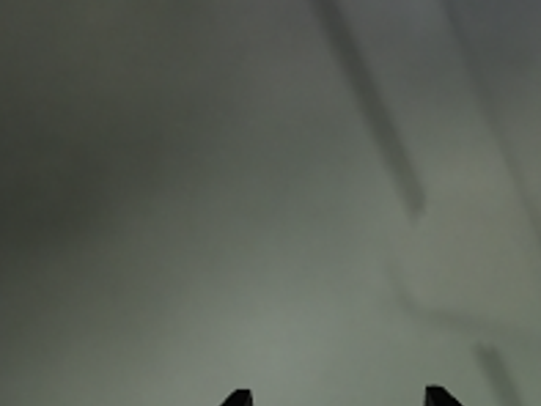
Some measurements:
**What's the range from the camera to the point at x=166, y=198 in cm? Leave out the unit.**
24.1

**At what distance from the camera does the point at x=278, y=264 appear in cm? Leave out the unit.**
24.4

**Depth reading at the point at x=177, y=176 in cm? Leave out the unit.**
24.1

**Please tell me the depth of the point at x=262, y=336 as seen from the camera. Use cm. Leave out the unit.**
24.6

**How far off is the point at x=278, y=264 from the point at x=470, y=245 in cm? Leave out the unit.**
8.0

